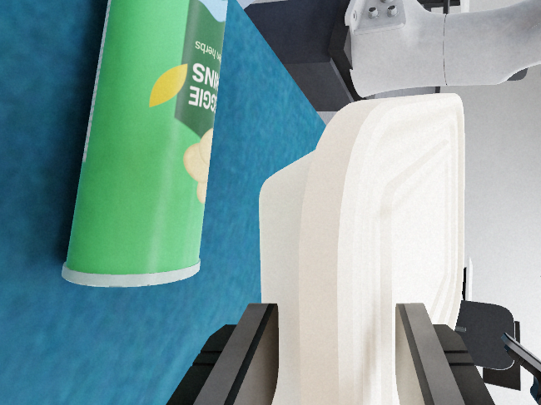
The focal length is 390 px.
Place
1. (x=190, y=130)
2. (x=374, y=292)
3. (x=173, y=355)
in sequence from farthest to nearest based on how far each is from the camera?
(x=173, y=355)
(x=190, y=130)
(x=374, y=292)

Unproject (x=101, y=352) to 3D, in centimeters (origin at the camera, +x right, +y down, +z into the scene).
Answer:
(-9.6, 8.5, 29.2)

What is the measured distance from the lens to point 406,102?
0.101 meters

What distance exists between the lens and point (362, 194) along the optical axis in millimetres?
76

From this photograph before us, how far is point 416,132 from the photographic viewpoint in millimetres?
123

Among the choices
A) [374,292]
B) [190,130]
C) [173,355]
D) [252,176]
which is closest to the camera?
[374,292]

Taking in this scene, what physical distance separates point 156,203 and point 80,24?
0.115 meters

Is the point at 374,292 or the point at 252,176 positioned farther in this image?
the point at 252,176

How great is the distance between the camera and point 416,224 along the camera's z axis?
13.8 centimetres

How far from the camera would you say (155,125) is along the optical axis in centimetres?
21.8

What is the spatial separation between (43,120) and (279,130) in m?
0.247

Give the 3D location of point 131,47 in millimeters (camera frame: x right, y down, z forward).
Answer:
(-71, -84, 215)

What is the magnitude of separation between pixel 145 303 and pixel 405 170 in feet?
0.790

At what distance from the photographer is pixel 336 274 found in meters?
0.074

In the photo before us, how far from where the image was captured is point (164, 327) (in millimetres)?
334

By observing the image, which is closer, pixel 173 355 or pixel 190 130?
pixel 190 130

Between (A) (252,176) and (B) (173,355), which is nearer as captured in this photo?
(B) (173,355)

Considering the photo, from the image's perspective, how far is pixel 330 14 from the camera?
57.6cm

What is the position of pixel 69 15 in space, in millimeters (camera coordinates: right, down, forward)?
(-109, -108, 232)

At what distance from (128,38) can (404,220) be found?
0.176 meters

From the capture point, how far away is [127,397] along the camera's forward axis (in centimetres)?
31.6

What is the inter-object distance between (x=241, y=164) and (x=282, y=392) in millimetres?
283

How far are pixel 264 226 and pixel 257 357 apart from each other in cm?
4.0
